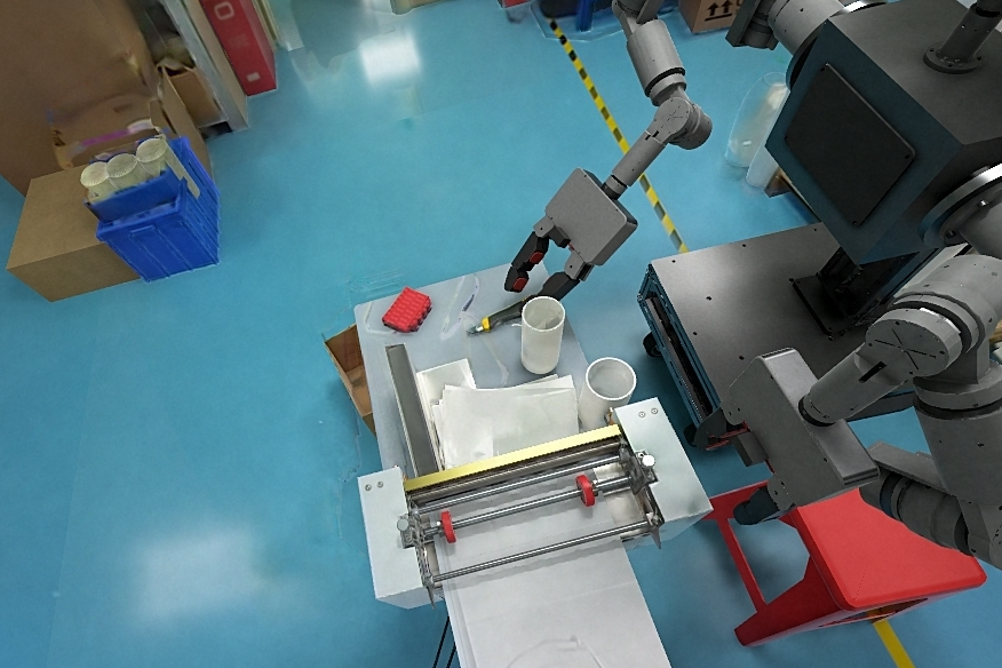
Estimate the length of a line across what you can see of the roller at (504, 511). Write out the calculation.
True span ≈ 33.4 cm
Edge pixels: (424, 533), (627, 479)
Span in pixels = √((627 - 424)² + (533 - 479)²) = 210 px
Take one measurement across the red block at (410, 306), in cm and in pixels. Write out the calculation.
True span ≈ 11.5 cm
Edge pixels: (395, 330), (420, 292)
Span in pixels = √((420 - 395)² + (330 - 292)²) = 45 px
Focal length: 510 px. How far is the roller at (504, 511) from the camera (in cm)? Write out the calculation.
Distance from the camera = focal length · true span / span in pixels = 510 · 33.4 / 210 = 81.1 cm
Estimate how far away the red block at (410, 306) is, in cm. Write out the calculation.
Distance from the camera = focal length · true span / span in pixels = 510 · 11.5 / 45 = 130.3 cm
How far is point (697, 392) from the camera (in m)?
1.39
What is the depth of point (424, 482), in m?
0.83
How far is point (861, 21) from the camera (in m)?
0.80
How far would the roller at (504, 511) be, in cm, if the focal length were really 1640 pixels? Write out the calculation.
Distance from the camera = focal length · true span / span in pixels = 1640 · 33.4 / 210 = 260.8 cm
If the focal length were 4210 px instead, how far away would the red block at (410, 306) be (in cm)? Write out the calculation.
Distance from the camera = focal length · true span / span in pixels = 4210 · 11.5 / 45 = 1075.9 cm
